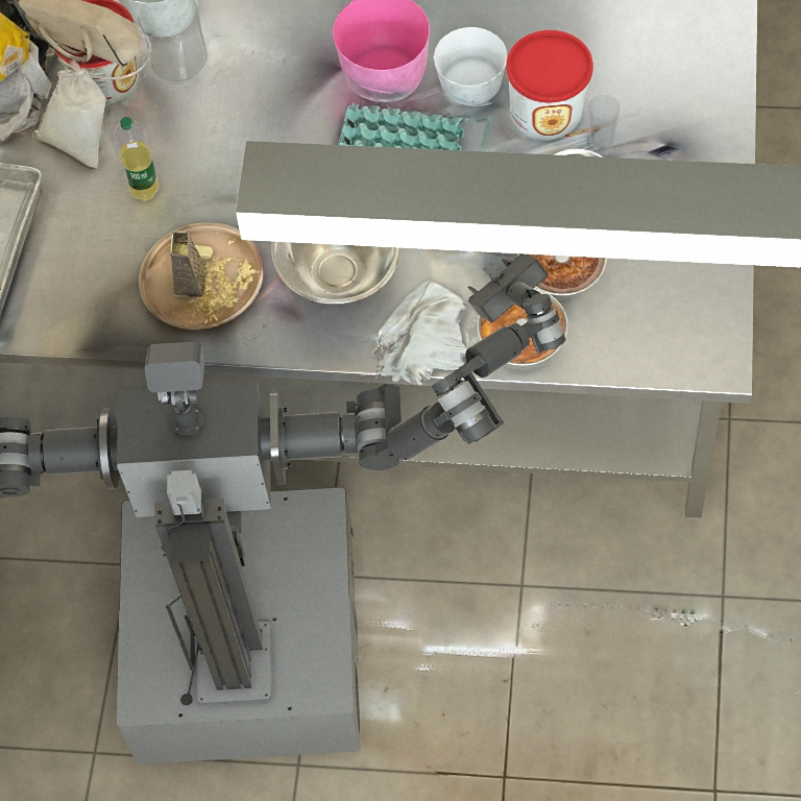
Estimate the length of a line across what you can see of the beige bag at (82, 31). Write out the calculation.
Physical size ≈ 24.8 cm
Opposite edges: (33, 29), (138, 34)
Apparent size = √((138 − 33)² + (34 − 29)²) = 105 px
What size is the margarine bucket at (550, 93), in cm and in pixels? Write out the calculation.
Physical size ≈ 25.0 cm
Opposite edges: (549, 30), (549, 139)
Apparent size = 139 − 30 = 109 px
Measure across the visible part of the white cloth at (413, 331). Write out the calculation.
Physical size ≈ 18.2 cm
Opposite edges: (382, 326), (462, 339)
Apparent size = √((462 − 382)² + (339 − 326)²) = 81 px
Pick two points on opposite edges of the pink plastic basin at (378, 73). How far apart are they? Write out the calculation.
Physical size ≈ 20.8 cm
Opposite edges: (337, 51), (427, 51)
Apparent size = 427 − 337 = 90 px
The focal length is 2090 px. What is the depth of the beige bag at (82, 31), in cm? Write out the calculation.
Depth = focal length × physical size / apparent size = 2090 × 24.8 / 105 = 493.6 cm
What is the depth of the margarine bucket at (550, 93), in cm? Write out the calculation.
Depth = focal length × physical size / apparent size = 2090 × 25.0 / 109 = 479.4 cm
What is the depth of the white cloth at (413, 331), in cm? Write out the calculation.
Depth = focal length × physical size / apparent size = 2090 × 18.2 / 81 = 469.6 cm
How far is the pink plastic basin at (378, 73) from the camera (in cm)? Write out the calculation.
Depth = focal length × physical size / apparent size = 2090 × 20.8 / 90 = 483.0 cm
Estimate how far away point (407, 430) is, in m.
4.162
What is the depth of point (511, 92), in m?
4.788
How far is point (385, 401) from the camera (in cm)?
428.7
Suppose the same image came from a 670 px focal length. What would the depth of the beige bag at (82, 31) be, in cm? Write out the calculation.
Depth = focal length × physical size / apparent size = 670 × 24.8 / 105 = 158.2 cm
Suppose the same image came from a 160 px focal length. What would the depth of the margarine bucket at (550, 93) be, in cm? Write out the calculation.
Depth = focal length × physical size / apparent size = 160 × 25.0 / 109 = 36.7 cm
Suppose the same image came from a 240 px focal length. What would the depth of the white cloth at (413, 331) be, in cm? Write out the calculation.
Depth = focal length × physical size / apparent size = 240 × 18.2 / 81 = 53.9 cm
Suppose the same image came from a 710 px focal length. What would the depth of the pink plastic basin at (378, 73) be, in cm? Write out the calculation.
Depth = focal length × physical size / apparent size = 710 × 20.8 / 90 = 164.1 cm
